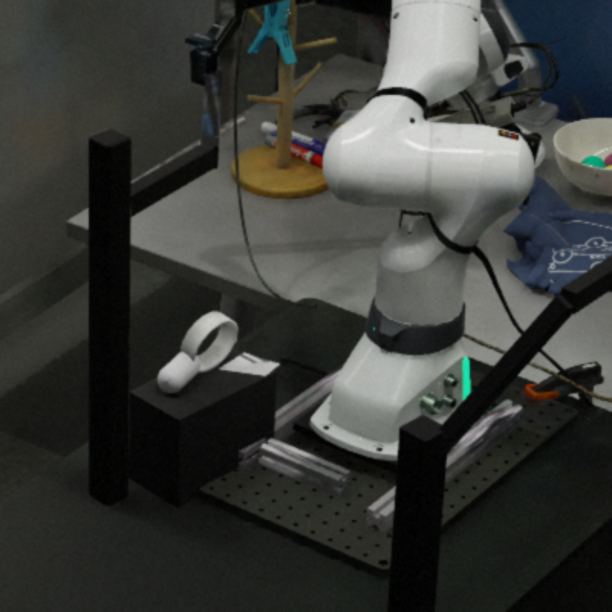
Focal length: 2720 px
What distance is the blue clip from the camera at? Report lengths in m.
4.10

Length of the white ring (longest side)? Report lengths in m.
0.12

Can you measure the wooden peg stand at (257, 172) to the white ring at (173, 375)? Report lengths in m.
0.97

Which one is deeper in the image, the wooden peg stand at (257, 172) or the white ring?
wooden peg stand

